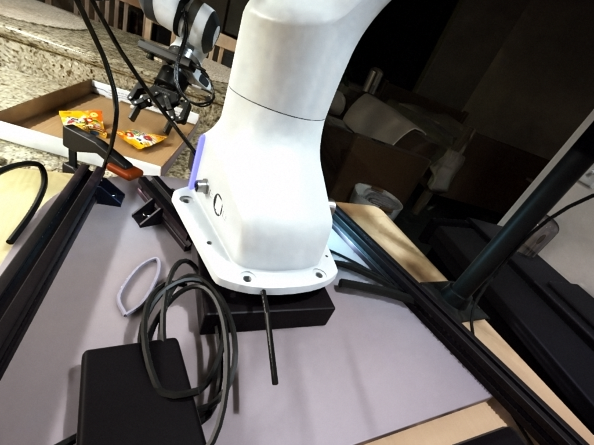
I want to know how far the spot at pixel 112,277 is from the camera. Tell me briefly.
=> Estimated at 31.0 cm.
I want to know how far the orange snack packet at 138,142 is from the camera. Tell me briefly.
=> Estimated at 75.3 cm.
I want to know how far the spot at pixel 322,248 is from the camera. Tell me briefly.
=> Estimated at 32.6 cm.
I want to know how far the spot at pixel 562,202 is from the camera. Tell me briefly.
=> Estimated at 126.8 cm.
